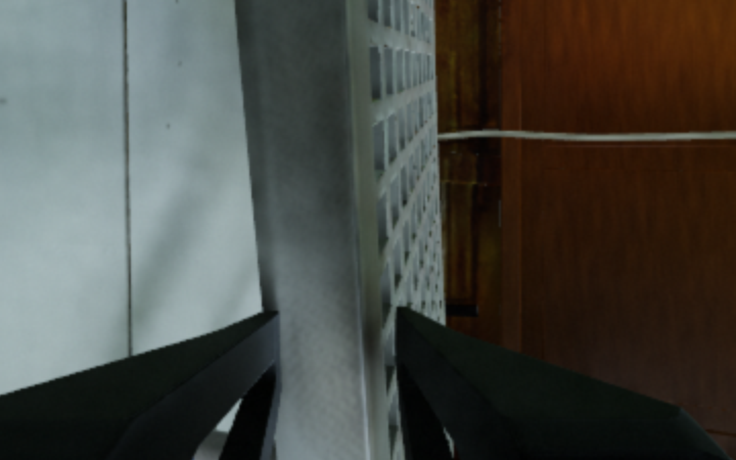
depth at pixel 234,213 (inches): 17.8
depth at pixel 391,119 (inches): 5.5
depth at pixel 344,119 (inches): 3.6
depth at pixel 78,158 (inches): 10.7
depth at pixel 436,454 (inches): 3.9
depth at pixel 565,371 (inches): 2.4
